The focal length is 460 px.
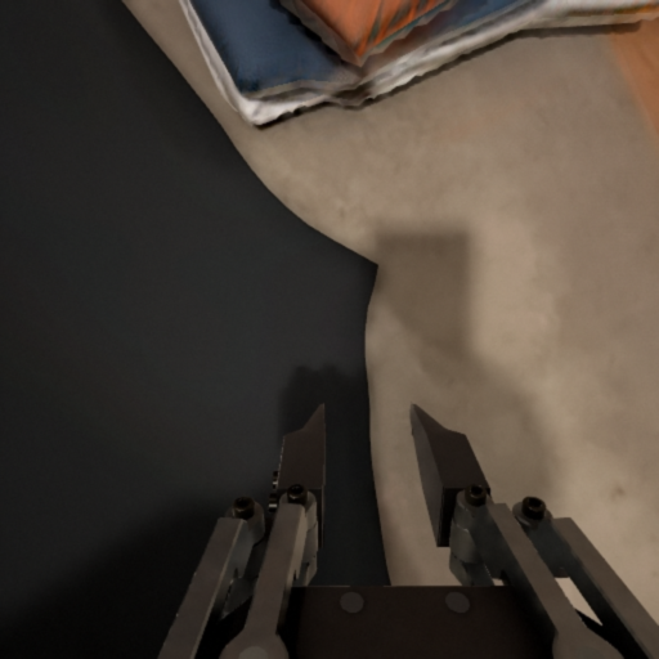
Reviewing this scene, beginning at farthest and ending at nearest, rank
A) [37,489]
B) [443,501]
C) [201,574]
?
1. [37,489]
2. [443,501]
3. [201,574]

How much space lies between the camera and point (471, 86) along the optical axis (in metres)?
0.223

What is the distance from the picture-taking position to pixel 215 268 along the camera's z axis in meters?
0.210

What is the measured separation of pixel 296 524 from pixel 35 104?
22.4cm

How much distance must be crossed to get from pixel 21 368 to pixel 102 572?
9.7cm

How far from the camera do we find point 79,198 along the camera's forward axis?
210 millimetres

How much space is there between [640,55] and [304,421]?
24.3cm

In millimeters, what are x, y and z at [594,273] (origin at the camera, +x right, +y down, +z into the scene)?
(127, -27, 220)

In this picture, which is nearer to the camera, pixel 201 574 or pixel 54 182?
pixel 201 574

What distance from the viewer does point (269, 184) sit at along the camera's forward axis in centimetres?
21.7

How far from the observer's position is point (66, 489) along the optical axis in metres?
0.203

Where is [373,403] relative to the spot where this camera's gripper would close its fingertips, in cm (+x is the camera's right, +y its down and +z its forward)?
(0.6, 0.3, 3.3)

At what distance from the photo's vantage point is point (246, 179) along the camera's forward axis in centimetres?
21.3

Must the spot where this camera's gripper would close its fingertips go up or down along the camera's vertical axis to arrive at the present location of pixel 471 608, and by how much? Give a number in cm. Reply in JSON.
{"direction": "down", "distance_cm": 2.0}

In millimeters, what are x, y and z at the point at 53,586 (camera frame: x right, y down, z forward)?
(-121, 112, 201)

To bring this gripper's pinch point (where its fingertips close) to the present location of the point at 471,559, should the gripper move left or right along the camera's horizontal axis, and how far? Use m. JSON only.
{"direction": "right", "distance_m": 0.021}

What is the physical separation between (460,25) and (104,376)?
0.208 m

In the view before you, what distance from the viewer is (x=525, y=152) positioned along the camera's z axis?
0.728ft

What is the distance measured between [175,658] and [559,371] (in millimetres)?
200

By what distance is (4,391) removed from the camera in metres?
0.204

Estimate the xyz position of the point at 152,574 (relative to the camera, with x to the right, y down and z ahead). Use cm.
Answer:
(-7.8, 10.8, 20.3)

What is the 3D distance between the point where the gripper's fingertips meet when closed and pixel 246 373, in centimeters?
6.0

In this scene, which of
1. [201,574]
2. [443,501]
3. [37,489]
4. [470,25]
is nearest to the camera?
[201,574]

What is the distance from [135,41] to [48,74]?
0.140 feet

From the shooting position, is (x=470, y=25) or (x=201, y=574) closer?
(x=201, y=574)

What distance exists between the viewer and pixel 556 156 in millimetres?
222

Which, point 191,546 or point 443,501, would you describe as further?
point 191,546
